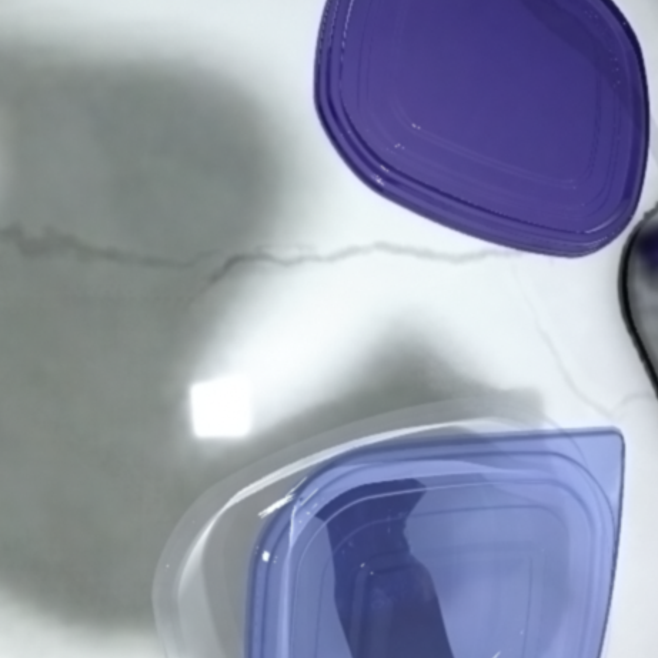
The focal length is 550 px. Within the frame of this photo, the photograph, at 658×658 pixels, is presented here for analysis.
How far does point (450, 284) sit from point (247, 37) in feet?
0.453

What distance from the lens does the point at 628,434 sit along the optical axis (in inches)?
9.41

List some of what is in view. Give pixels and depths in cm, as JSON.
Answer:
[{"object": "purple lid", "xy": [408, 79], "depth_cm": 22.3}]

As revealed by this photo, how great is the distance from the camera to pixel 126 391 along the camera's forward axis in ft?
0.671

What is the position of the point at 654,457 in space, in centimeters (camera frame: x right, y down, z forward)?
(16.5, 6.2, 24.1)

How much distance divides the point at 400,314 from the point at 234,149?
95mm

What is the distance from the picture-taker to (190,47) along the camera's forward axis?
21.4 cm

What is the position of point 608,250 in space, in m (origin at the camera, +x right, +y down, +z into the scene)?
(0.134, -0.038, 0.241)

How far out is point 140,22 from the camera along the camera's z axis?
0.211 m

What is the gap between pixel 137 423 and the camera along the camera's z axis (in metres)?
0.205

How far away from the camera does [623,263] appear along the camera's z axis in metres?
0.242

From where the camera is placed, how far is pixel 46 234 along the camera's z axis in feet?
0.662

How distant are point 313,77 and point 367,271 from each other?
8.8cm

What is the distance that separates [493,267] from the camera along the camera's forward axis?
23.0 cm

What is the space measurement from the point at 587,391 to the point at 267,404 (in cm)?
14.5
